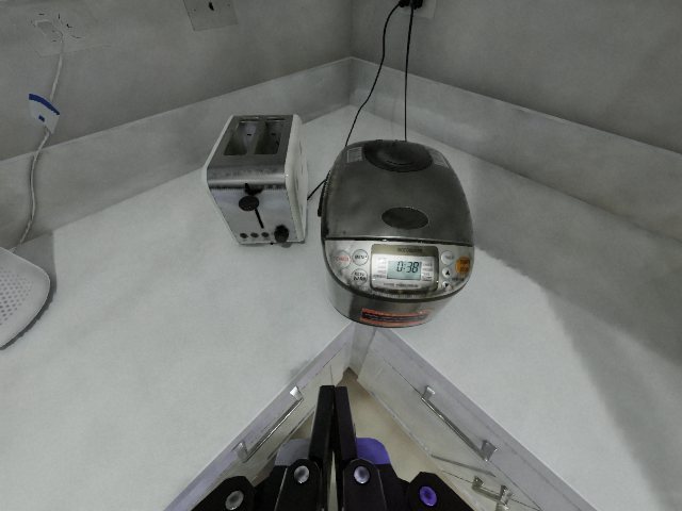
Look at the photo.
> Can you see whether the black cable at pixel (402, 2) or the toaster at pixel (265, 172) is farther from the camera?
black cable
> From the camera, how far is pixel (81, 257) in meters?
0.508
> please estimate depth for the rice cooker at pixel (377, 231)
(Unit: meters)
0.299
